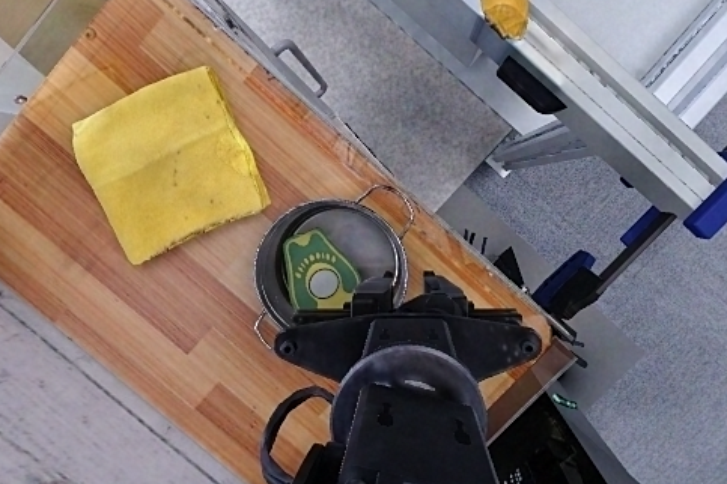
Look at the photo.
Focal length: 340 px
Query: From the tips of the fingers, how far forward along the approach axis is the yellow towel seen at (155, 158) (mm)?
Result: It's 53 millimeters.
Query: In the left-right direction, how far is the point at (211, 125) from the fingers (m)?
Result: Close to 0.137 meters to the left.
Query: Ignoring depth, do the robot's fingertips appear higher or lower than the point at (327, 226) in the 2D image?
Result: The robot's fingertips are lower in the 2D image.
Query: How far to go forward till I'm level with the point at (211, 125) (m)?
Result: That'd be 0.052 meters.
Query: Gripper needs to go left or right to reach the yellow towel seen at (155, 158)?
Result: Left, I think.
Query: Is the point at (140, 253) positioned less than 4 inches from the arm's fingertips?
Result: nope
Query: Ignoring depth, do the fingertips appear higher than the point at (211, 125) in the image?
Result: Nope.
